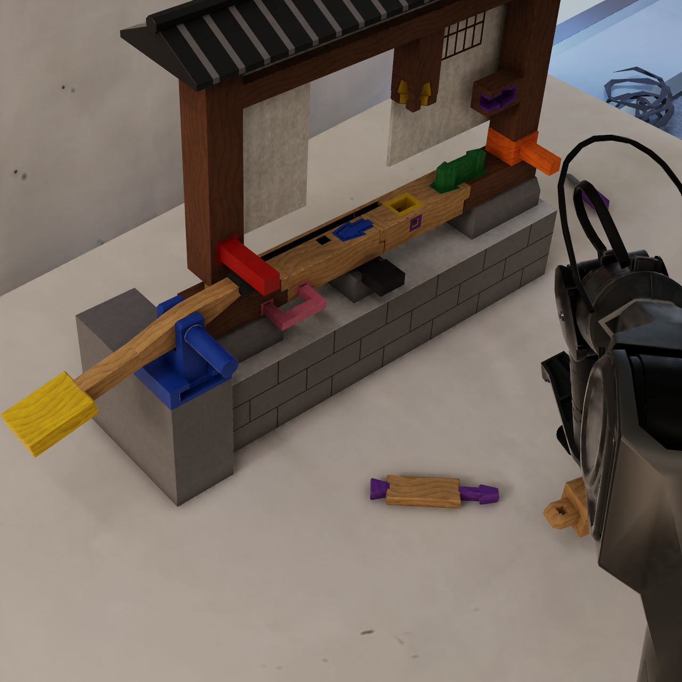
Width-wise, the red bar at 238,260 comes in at 1.9 centimeters.
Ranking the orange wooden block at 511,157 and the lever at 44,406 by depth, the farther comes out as the orange wooden block.
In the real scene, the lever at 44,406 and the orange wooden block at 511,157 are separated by 47.0 centimeters, point to point.
